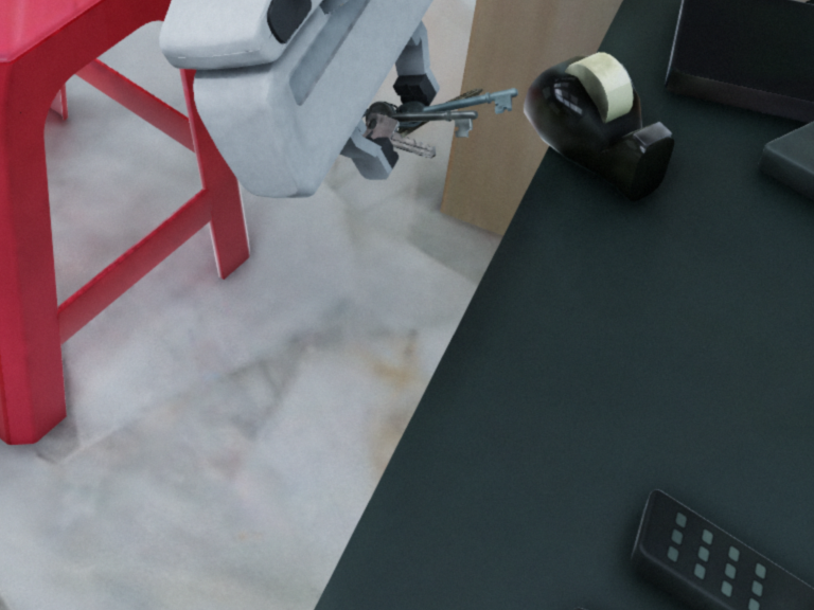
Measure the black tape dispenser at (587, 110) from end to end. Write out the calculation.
True size ≈ 10.2 cm
Edges: (555, 64), (648, 194)
Size in the image = sqrt((648 - 555)^2 + (194 - 64)^2) = 160 px
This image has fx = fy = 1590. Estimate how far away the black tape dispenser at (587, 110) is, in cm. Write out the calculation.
Depth = focal length * true size / size in the image = 1590 * 10.2 / 160 = 101.4 cm
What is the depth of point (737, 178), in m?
1.03
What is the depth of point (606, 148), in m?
1.00
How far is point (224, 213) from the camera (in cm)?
163.1
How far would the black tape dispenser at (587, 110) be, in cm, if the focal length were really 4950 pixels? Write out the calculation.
Depth = focal length * true size / size in the image = 4950 * 10.2 / 160 = 315.6 cm
